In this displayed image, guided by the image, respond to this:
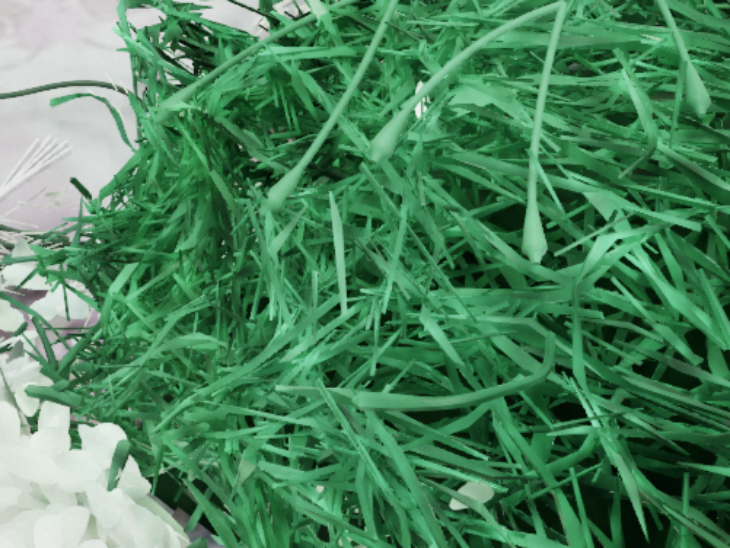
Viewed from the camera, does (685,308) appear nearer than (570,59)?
Yes

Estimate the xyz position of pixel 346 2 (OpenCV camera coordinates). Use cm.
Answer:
(-0.4, -5.7, 44.9)

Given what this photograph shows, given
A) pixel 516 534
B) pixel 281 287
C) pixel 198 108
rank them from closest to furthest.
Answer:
pixel 516 534, pixel 281 287, pixel 198 108

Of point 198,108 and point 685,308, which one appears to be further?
point 198,108

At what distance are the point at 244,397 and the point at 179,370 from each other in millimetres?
54

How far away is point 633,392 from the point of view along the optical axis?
389 millimetres

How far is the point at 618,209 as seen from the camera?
40.1cm

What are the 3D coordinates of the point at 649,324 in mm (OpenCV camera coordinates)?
(53, 9, 397)

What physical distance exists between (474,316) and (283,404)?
0.142 ft

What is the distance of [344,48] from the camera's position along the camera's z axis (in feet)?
1.46

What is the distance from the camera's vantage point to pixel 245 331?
1.425 ft

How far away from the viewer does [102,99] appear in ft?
1.89

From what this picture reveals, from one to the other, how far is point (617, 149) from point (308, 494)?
88 mm

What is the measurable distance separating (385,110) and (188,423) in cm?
7.5

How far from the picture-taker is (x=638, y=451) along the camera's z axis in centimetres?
41.7

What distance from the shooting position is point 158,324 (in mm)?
462

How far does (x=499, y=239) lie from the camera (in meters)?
0.40
